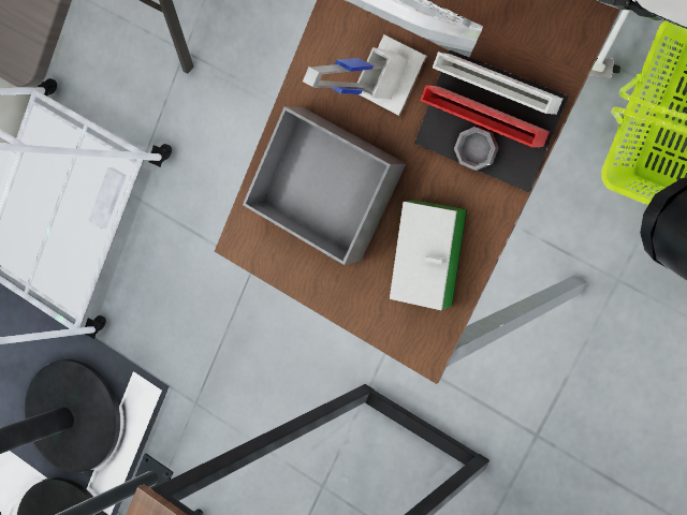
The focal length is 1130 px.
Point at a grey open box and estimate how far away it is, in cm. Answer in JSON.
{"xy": [334, 207], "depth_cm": 162.8}
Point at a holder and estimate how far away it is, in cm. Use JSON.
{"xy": [493, 142], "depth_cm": 150.8}
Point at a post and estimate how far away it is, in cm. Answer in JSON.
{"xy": [74, 387], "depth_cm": 296.1}
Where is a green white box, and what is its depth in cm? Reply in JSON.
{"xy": [432, 278], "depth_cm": 153.2}
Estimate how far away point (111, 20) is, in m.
2.842
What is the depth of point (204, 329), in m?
2.815
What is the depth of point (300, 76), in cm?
163.8
